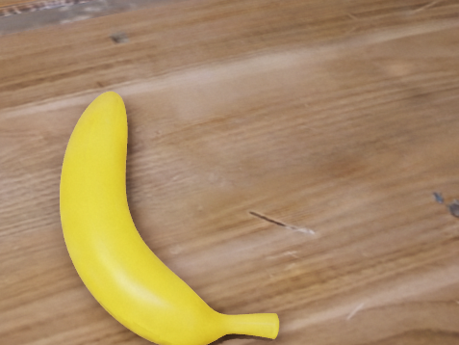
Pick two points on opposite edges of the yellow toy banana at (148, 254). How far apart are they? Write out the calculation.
Physical span ≈ 13.2 cm
Edges: (68, 142), (211, 342)
Apparent span = √((211 − 68)² + (342 − 142)²) = 246 px
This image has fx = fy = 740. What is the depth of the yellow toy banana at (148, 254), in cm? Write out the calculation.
Distance = focal length × physical span / apparent span = 740 × 13.2 / 246 = 39.7 cm
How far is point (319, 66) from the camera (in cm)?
49.0
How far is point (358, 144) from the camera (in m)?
0.455
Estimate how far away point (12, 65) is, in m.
0.470
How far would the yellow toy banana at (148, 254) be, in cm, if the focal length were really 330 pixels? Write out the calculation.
Distance = focal length × physical span / apparent span = 330 × 13.2 / 246 = 17.7 cm
